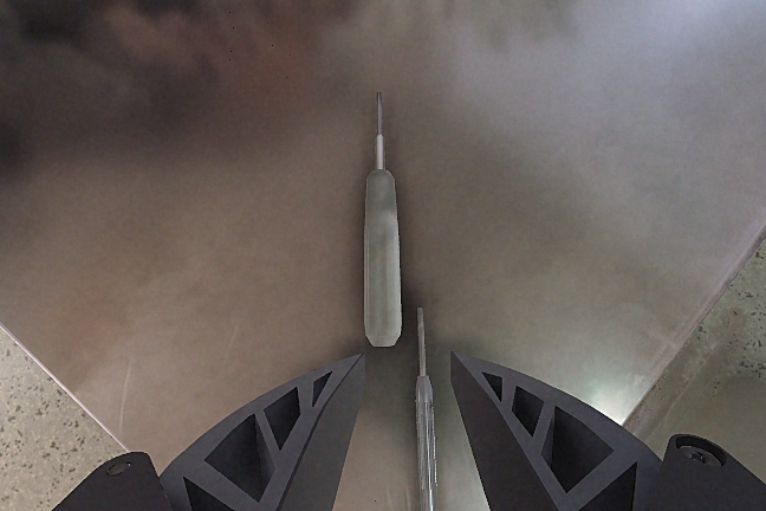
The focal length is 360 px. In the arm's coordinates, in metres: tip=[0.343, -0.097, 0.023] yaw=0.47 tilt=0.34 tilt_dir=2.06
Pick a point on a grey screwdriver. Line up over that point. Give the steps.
Grey screwdriver: pixel (377, 237)
Going straight down, the gripper lands at: (407, 372)
Gap right in the image: about -0.009 m
Gap up in the image: about 0.051 m
Image right, in the arm's axes = (cos(yaw), sin(yaw)) = (cos(0.47), sin(0.47)) = (0.892, 0.453)
Image up, in the arm's axes = (-sin(yaw), cos(yaw)) = (-0.453, 0.892)
Move = gap right * image right + gap up * image up = -0.009 * (0.892, 0.453) + 0.051 * (-0.453, 0.892) = (-0.031, 0.041) m
New position = tip + move = (0.343, -0.097) + (-0.031, 0.041) = (0.312, -0.056) m
Distance to move = sqrt((-0.031)^2 + 0.041^2) = 0.051 m
Already lined up (within 0.02 m)? 0.051 >= 0.02, so no
